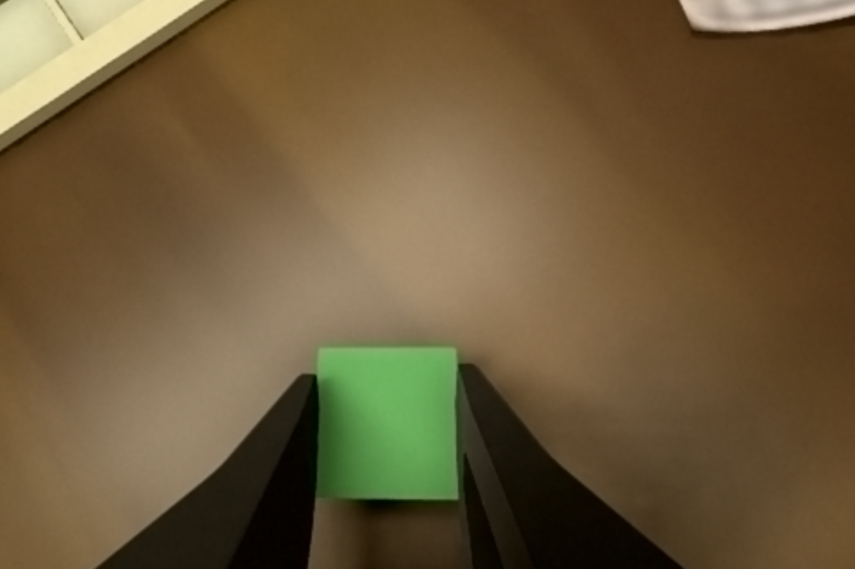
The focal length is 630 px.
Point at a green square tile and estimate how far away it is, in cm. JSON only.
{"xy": [396, 449], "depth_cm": 11.2}
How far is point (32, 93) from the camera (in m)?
0.162
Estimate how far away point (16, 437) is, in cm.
14.3
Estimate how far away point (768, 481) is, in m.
0.130
